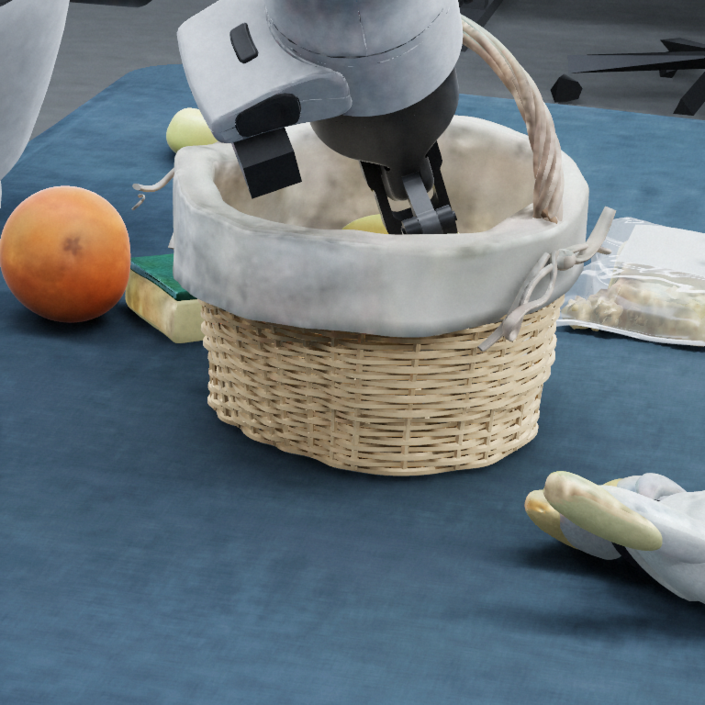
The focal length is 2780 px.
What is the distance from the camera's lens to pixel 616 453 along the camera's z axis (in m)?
1.421

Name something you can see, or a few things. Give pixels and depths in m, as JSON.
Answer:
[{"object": "orange", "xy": [55, 248], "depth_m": 1.525}]

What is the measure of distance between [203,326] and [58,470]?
0.120 m

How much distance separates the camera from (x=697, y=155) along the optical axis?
2007 mm

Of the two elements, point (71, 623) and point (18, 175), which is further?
point (18, 175)

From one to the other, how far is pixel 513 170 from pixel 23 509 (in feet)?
1.117

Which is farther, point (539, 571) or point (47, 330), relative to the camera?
point (47, 330)

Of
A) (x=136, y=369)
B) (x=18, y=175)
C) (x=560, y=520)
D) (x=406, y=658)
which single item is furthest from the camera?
(x=18, y=175)

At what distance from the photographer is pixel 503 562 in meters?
1.279

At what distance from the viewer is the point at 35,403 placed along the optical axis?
1.440m

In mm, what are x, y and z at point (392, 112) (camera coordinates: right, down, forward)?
(19, -111, 1290)

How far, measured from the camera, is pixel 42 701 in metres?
1.116

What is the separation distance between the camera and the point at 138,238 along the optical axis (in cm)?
173.0

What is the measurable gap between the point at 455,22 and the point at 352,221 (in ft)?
0.696

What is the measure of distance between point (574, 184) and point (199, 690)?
0.392m

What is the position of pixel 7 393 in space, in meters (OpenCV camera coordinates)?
(-0.180, 0.021, 1.452)

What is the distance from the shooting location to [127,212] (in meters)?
1.782

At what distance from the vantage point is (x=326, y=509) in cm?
132.7
